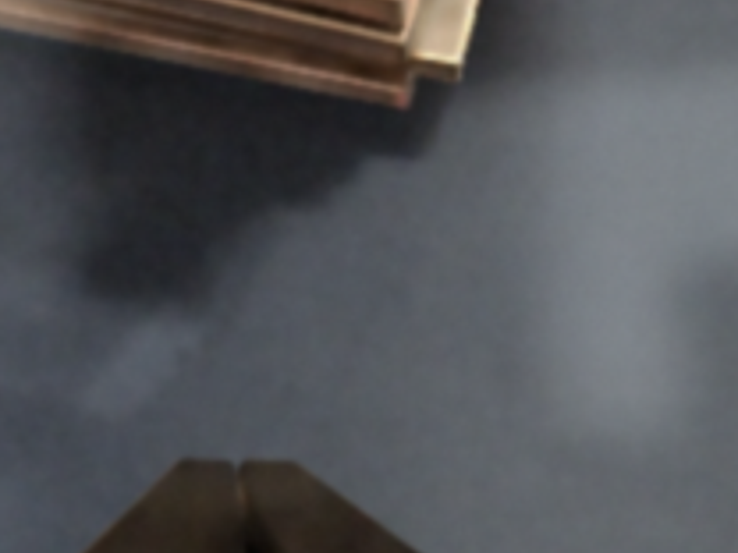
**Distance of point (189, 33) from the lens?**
23.7 cm

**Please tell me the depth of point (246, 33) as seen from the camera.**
22.9 cm

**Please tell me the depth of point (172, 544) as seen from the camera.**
8.8 cm

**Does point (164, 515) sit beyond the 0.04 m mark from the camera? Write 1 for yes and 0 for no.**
1

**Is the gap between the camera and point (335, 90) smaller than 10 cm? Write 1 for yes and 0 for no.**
0

